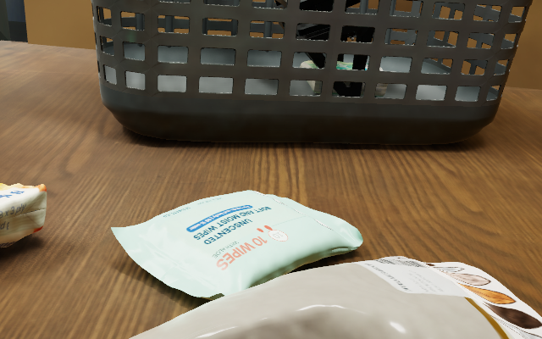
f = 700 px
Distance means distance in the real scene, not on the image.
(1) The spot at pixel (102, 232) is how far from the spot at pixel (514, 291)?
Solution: 23.0 centimetres.
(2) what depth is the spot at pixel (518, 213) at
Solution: 48.6 centimetres.
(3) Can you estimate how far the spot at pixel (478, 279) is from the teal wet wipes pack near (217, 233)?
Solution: 14.2 centimetres.
